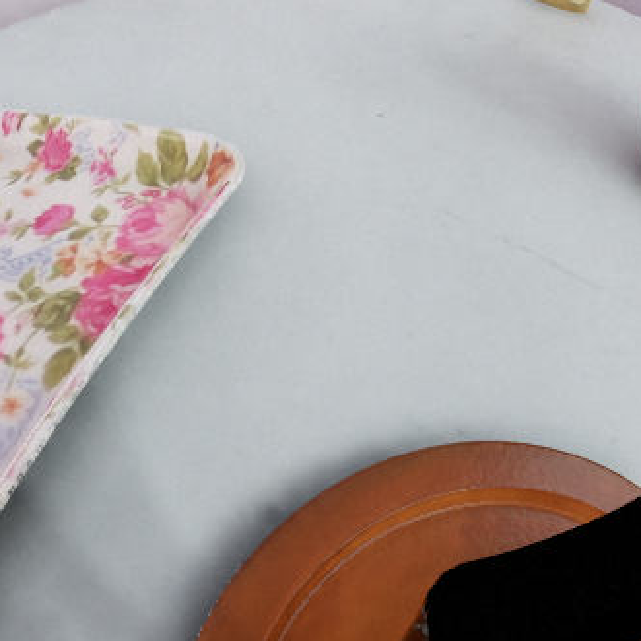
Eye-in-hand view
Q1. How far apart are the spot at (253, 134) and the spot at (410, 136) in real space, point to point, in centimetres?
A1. 6.0 cm

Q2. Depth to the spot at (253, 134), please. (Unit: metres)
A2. 0.197 m

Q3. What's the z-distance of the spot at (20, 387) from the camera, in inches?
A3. 4.5 in

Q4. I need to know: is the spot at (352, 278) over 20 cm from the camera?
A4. no

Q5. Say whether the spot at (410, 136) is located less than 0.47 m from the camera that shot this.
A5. yes

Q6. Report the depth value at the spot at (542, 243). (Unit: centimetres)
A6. 16.3 cm

